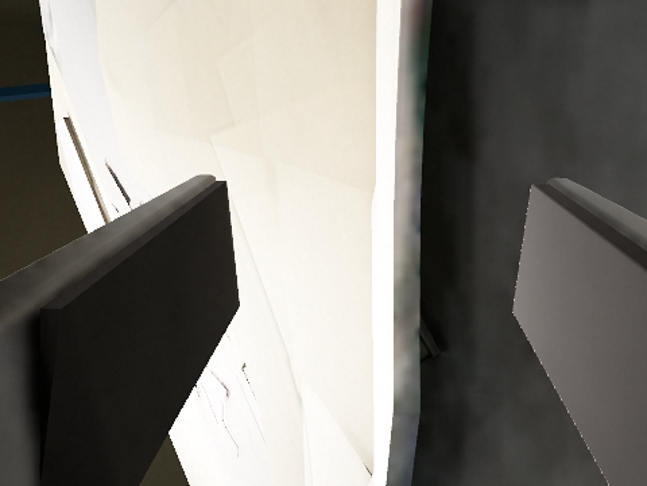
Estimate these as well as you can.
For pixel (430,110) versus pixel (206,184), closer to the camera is pixel (206,184).
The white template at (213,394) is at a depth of 33.7 inches.
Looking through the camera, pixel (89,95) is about 36.8 inches away.
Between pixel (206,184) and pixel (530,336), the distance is 2.6 inches.
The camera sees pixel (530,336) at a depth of 3.2 inches.
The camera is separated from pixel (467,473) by 11.7 inches.
